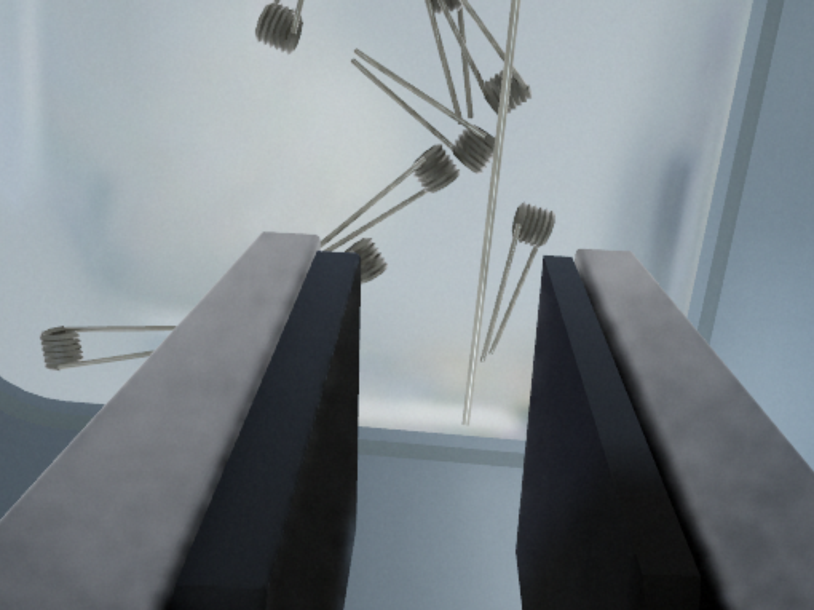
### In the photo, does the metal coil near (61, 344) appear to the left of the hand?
Yes.

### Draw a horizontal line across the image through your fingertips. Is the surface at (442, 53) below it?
No.

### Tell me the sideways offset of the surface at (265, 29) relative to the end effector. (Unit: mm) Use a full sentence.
The sideways correction needed to align the end effector with the surface at (265, 29) is 17 millimetres left.

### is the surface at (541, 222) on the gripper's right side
Yes.

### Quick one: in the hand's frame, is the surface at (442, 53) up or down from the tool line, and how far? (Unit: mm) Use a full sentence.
For the arm to point straight at the surface at (442, 53), its up/down shift in the tool frame is 21 millimetres up.

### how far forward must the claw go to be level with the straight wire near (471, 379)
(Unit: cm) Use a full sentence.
Only counting the approach direction, the straight wire near (471, 379) is forward of the fingertip plane by 3.3 centimetres.

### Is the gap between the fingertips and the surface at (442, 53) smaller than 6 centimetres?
Yes.

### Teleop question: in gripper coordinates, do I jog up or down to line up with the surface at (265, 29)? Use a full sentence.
In the gripper frame, pointing straight at the surface at (265, 29) requires the gripper to move up.

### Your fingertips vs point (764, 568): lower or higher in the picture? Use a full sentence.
The fingertips are higher in the picture.

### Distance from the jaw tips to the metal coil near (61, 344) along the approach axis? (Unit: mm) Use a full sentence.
Along the gripper's pointing direction, the metal coil near (61, 344) lies ahead of the fingertips by 32 millimetres.

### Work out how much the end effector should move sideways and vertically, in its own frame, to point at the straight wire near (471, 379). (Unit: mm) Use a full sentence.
The sideways and vertical offset from the gripper's axis to the straight wire near (471, 379) is 3 millimetres right and 13 millimetres down.

